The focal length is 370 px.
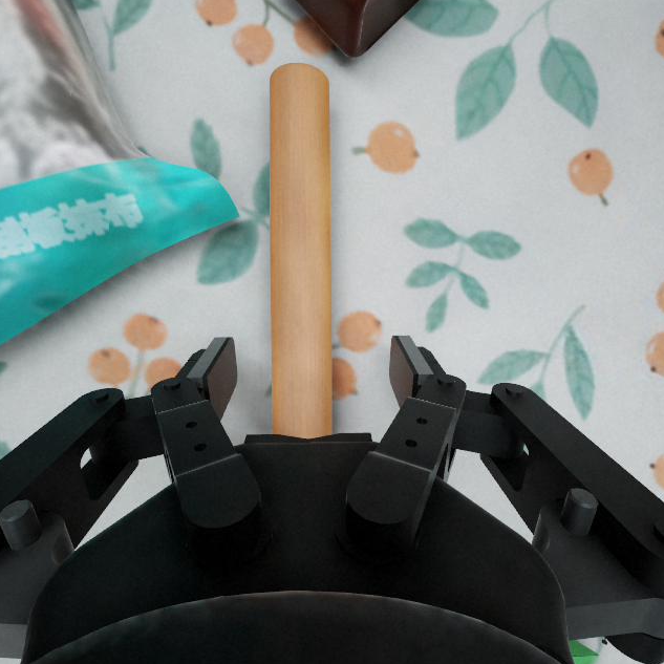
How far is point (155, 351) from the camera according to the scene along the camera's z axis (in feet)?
0.581

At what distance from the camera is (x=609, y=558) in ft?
0.220

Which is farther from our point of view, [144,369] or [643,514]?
[144,369]

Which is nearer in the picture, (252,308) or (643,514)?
(643,514)

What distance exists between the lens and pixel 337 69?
0.578 ft

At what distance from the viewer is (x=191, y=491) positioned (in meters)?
0.062

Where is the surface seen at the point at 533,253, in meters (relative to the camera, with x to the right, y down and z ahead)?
(0.100, -0.039, 0.182)

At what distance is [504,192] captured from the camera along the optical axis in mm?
181

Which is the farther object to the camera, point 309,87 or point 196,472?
point 309,87

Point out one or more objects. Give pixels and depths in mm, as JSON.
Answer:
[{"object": "wooden rod", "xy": [308, 189], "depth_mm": 153}]

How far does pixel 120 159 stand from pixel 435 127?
0.141 m

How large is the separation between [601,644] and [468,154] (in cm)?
26.0

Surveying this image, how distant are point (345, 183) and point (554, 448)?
14.3 cm

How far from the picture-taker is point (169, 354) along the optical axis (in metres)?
0.177

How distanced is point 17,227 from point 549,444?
7.28 inches

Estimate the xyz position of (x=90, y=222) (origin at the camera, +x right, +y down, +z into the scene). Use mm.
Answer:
(-93, -42, 143)

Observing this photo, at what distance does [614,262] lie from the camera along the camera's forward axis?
18.4 cm

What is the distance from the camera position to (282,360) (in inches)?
6.15
